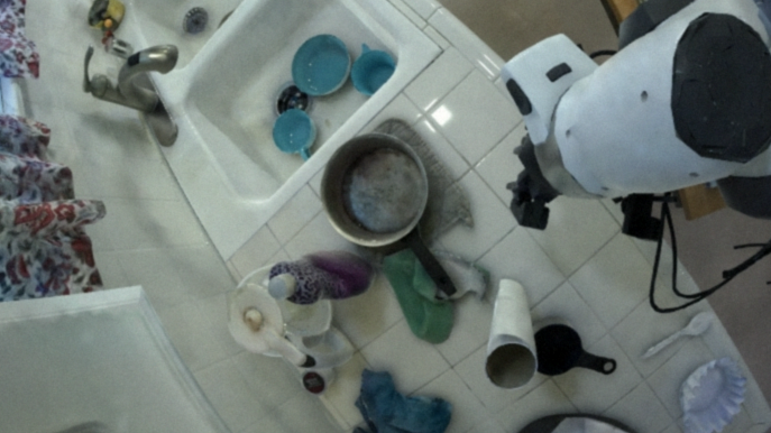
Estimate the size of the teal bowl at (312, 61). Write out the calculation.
Actual size ~ 14.1 cm
Opposite edges: (320, 35), (320, 95)
Size in pixels = 95 - 35 = 60 px
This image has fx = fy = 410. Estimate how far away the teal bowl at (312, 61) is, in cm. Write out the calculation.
Distance from the camera = focal length * actual size / size in pixels = 410 * 14.1 / 60 = 96.3 cm
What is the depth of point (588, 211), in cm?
53.8
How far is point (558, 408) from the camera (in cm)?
51.4
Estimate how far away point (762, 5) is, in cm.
34.9
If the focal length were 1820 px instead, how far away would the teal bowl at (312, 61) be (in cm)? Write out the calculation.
Distance from the camera = focal length * actual size / size in pixels = 1820 * 14.1 / 60 = 427.7 cm
